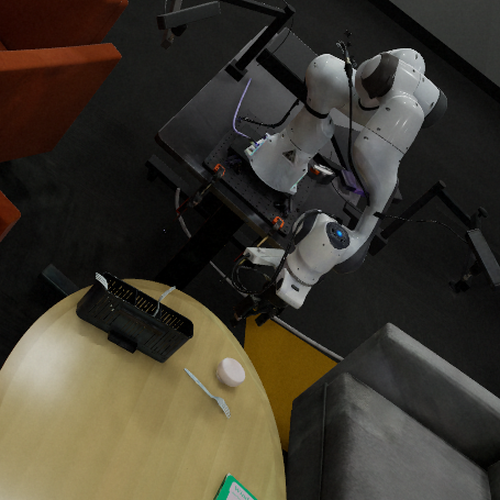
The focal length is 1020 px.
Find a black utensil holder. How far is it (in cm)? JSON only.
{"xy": [123, 320], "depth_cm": 236.4}
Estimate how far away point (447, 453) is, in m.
3.20
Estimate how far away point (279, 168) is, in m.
2.80
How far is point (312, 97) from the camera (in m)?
2.68
